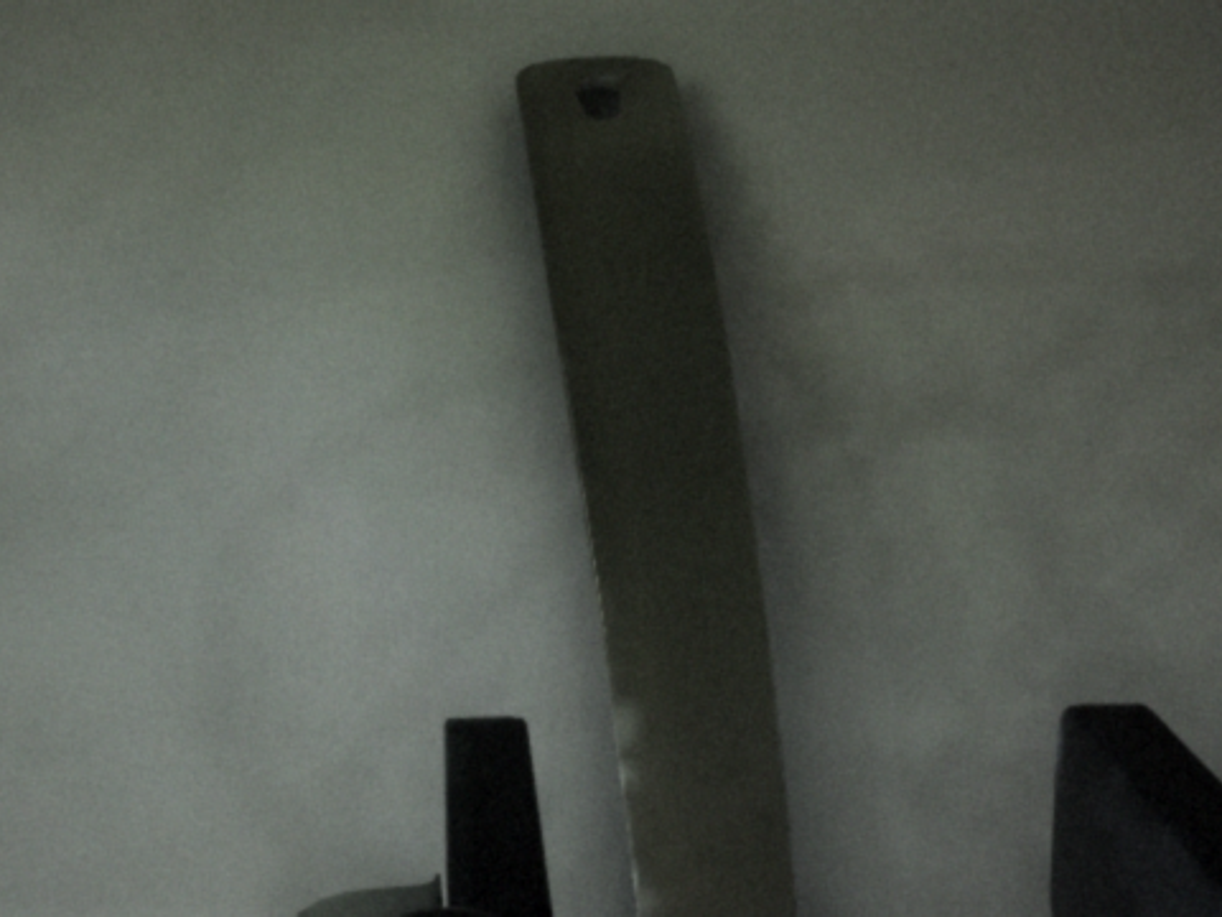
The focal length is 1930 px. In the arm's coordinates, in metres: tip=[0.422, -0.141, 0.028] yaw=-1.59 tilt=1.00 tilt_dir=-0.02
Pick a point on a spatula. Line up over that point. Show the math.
Spatula: pixel (653, 543)
Going straight down, the gripper lands at: (763, 889)
Gap right in the image ≈ -0.007 m
Gap up in the image ≈ 0.040 m
Image right, in the arm's axes = (cos(yaw), sin(yaw)) = (cos(-1.59), sin(-1.59)) = (-0.019, -1.000)
Image up, in the arm's axes = (-sin(yaw), cos(yaw)) = (1.000, -0.019)
Move = gap right · image right + gap up · image up = -0.007 · (-0.019, -1.000) + 0.040 · (1.000, -0.019) = (0.040, 0.006) m
Target = tip + move = (0.422, -0.141) + (0.040, 0.006) = (0.462, -0.135) m
Length of the move = √(0.040² + 0.006²) = 0.040 m
Lined up already (within 0.02 m)? 0.040 ≥ 0.02, so no
